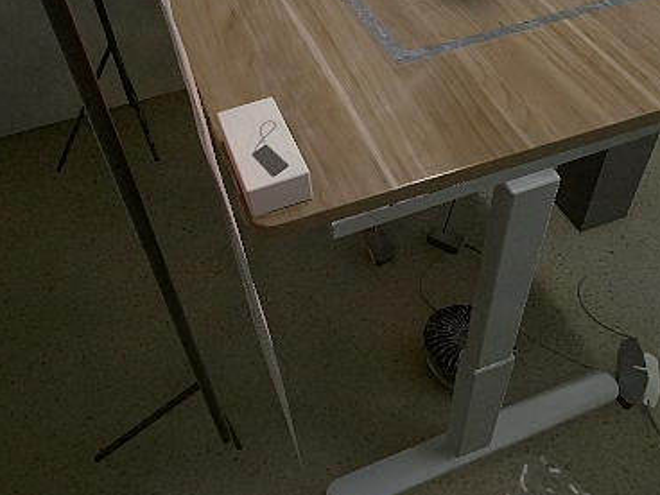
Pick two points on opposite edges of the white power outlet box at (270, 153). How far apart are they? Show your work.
True size ≈ 7.4 cm
Edges: (233, 168), (295, 144)
Apparent size = √((295 − 233)² + (168 − 144)²) = 66 px
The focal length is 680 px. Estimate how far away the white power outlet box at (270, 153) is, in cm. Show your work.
Distance from the camera = focal length × true size ÷ apparent size = 680 × 7.4 ÷ 66 = 76.2 cm
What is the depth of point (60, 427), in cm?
153.2
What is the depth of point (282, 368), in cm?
158.3
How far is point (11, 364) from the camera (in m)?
1.655
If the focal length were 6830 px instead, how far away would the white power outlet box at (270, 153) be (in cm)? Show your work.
Distance from the camera = focal length × true size ÷ apparent size = 6830 × 7.4 ÷ 66 = 765.8 cm
